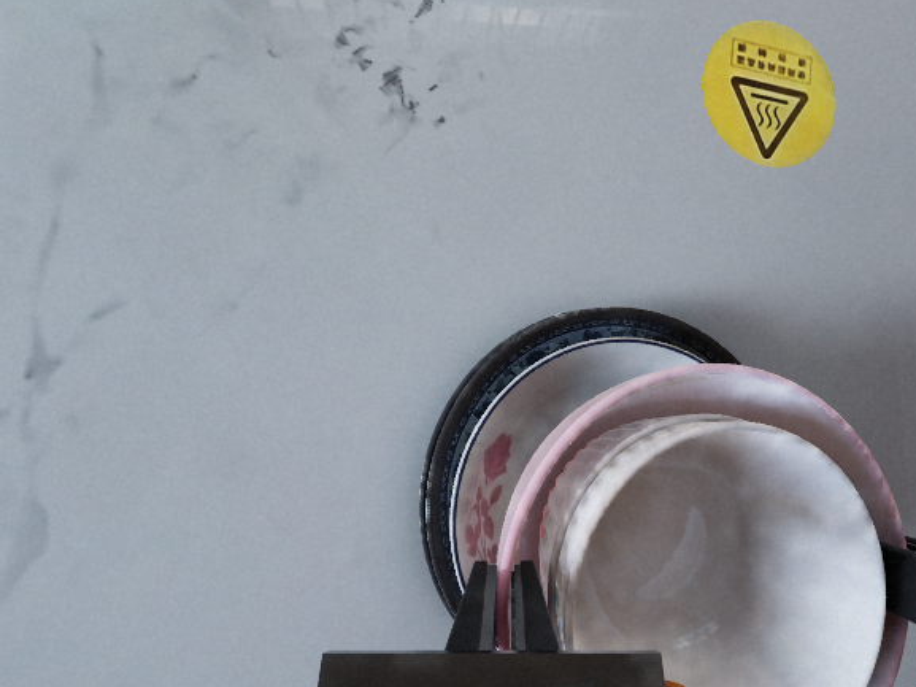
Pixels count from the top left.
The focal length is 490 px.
Along the approach vector, what's the offset from the TCP to the small white bowl located at (559, 522)? Use mm. Leave out the unit.
5
Tell me which way, left or right, the TCP should go for the small white bowl located at (559, 522).
right
